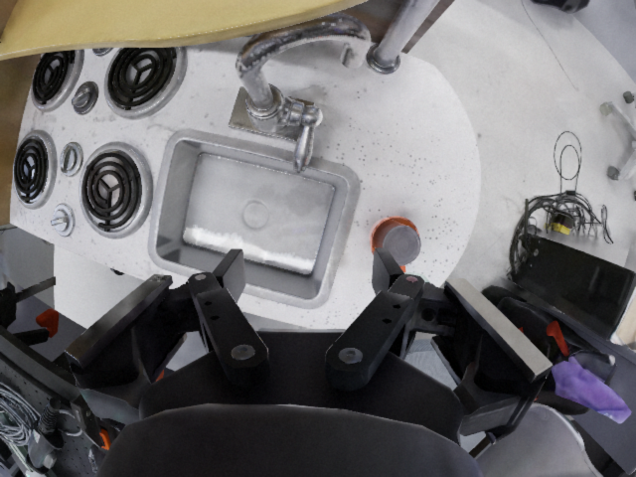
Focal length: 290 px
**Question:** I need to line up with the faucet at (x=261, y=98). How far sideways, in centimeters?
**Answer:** 4.3 cm to the left

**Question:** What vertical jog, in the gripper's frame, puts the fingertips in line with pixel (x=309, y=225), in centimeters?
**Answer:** 4.6 cm down

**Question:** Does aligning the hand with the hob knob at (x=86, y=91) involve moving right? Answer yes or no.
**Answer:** no

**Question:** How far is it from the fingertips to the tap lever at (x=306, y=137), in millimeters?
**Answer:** 176 mm

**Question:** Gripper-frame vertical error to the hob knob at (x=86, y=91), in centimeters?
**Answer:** 17.4 cm up

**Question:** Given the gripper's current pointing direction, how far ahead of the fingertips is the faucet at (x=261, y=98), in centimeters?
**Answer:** 9.8 cm

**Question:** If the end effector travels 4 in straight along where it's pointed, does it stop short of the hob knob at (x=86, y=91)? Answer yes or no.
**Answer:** yes

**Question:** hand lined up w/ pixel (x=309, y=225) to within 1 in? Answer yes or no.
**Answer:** no

